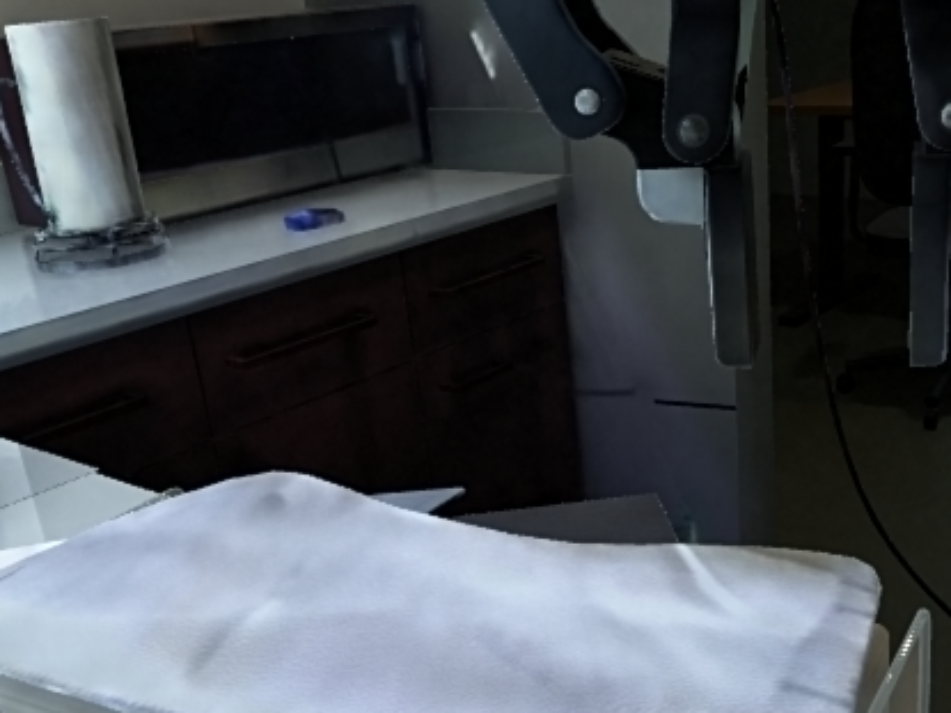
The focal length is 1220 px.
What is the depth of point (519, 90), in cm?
202.0
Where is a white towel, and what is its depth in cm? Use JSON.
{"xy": [342, 659], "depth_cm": 27.8}
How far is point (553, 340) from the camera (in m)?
2.08
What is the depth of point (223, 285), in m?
1.51
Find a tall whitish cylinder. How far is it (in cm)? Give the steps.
Position in the image: (79, 150)
Edge pixels: (43, 23), (83, 231)
Apparent size = √((83 - 43)² + (231 - 23)²) = 212 px
True size ≈ 25.0 cm
Depth = focal length × true size / apparent size = 1220 × 25.0 / 212 = 143.9 cm
